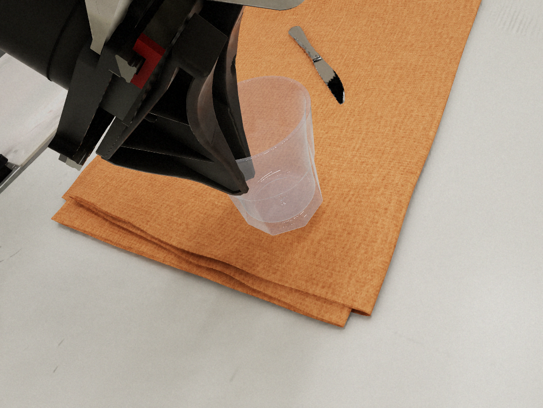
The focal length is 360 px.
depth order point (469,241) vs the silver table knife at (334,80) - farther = the silver table knife at (334,80)
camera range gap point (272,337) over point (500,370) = 0.054 metres
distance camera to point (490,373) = 0.203 metres
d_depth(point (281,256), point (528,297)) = 0.063 metres
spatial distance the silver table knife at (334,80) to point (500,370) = 0.305 metres
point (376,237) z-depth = 0.261 metres
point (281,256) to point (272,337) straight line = 0.060 metres
